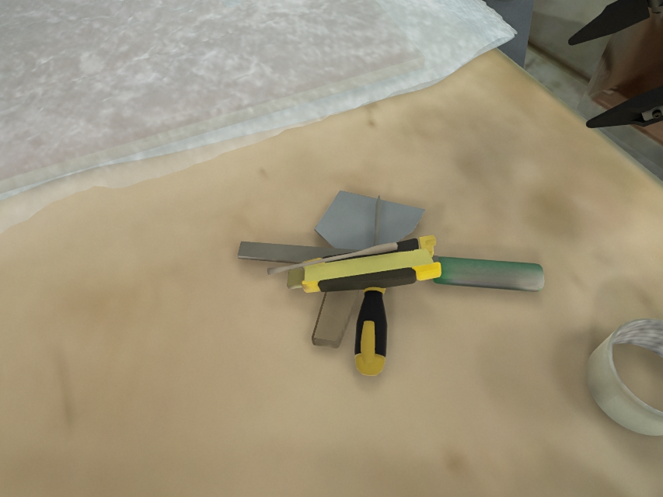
Question: camera to the green handled file seen at 535,283 distance pls
I need it in centimetres. Answer in a sentence.
Answer: The camera sees the green handled file seen at 535,283 at a depth of 44.3 centimeters.

Question: Checking: how far is the spot at pixel 521,61 from my camera right now, in centimetres? Answer in a sentence.
Answer: From where the picture was taken, the spot at pixel 521,61 is about 105.2 centimeters away.

Question: How far away from the viewer does the thin screwdriver seen at 372,249 sit, in centimetres? Answer in a sentence.
Answer: The depth at the thin screwdriver seen at 372,249 is 43.7 centimeters.

Question: Is the spot at pixel 628,403 less than 90 centimeters from the camera? True or false?
Answer: True.

